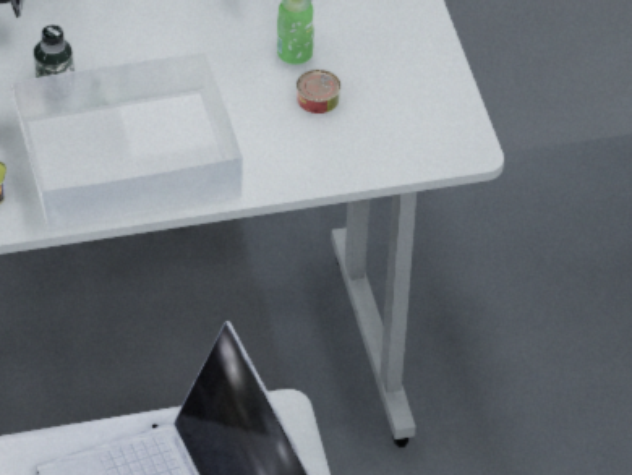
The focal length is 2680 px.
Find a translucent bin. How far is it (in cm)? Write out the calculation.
Location: (109, 148)
Edge pixels: (29, 156), (231, 121)
Size in the image = sqrt((231 - 29)^2 + (156 - 121)^2) = 205 px
Actual size: about 34.2 cm
Distance = focal length * actual size / size in the image = 2680 * 34.2 / 205 = 447.1 cm
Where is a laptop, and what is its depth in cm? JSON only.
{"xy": [198, 469], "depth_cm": 413.7}
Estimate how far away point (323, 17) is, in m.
4.694
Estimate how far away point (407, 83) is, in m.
4.585
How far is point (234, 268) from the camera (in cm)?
536.0
